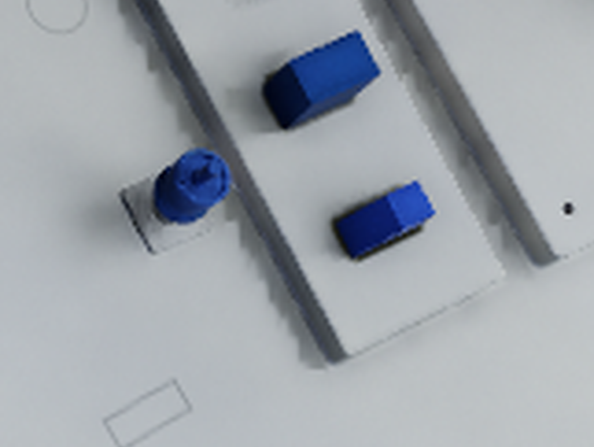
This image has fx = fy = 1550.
- What is the distance between the camera and the surface at (304,363)?
- 0.375 metres
- How far into the scene is the small blue block at pixel (352,227), counting from the camera?
- 0.375 metres
- what is distance of the small blue peg at pixel (197,186) to the camera
- 0.350 metres
- How far does the camera sit from the surface at (5,319)?
- 0.348 metres
- How far is the surface at (514,275) from me, looking through this camera?
- 0.406 metres
- Is the surface at (455,297) out past 0.26 metres from the camera?
- yes
- Estimate the distance between the camera and the surface at (311,9).
- 0.395 metres
